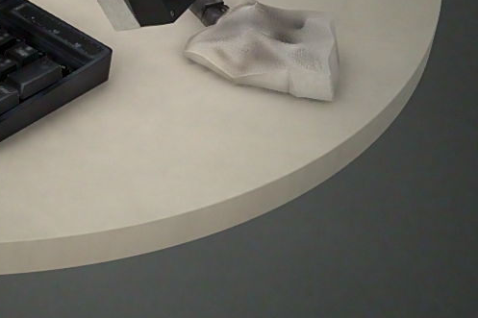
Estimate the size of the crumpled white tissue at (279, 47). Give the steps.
Actual size ≈ 9.6 cm
Endpoints: (195, 32), (339, 59)
Apparent size = √((339 - 195)² + (59 - 32)²) = 147 px
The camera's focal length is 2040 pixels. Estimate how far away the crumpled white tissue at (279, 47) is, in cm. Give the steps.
Distance from the camera = focal length × actual size / apparent size = 2040 × 9.6 / 147 = 133.2 cm
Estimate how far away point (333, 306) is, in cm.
230.1
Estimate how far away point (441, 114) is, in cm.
265.1
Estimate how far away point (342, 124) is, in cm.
129.3
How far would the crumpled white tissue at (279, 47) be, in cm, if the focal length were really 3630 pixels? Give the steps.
Distance from the camera = focal length × actual size / apparent size = 3630 × 9.6 / 147 = 237.1 cm
